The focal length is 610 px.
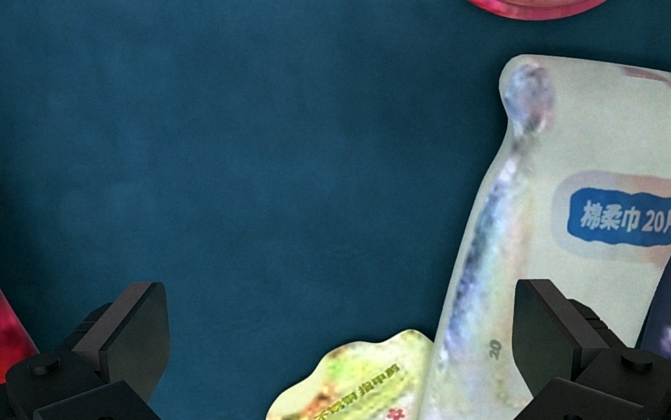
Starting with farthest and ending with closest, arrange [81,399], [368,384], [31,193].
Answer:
1. [368,384]
2. [31,193]
3. [81,399]

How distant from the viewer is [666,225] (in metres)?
0.251

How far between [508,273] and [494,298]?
0.040 ft

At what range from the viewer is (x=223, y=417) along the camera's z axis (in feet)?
0.894

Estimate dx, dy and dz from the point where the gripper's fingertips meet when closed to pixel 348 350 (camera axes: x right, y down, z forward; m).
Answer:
(0.004, 0.038, 0.115)

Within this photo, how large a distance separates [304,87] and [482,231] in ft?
0.305

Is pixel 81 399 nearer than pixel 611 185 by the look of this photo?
Yes

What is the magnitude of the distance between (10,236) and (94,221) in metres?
0.031

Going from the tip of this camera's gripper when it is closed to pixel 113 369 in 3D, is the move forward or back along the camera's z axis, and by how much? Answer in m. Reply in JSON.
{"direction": "back", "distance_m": 0.041}

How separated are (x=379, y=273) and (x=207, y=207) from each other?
0.081 metres

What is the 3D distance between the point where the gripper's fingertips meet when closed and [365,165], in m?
0.108

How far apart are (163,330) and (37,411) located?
6.3 cm

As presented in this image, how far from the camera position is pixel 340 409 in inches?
10.90

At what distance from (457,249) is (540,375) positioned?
0.146m

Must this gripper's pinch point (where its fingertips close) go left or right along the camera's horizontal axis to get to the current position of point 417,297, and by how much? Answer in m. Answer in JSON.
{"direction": "right", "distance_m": 0.036}

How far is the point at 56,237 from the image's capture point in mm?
236

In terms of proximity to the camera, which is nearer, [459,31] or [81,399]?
[81,399]

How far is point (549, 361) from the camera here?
0.123m

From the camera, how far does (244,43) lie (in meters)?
0.230

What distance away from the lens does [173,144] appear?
0.235 metres

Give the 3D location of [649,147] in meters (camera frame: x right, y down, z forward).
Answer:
(0.123, -0.025, 0.238)

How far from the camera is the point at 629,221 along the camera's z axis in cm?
24.6

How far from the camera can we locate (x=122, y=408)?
0.273 feet

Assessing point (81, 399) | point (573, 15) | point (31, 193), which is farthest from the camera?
point (573, 15)

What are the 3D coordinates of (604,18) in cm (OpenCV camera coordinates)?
(11.4, -8.1, 25.8)

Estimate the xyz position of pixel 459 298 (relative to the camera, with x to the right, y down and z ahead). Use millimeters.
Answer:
(53, 38, 257)
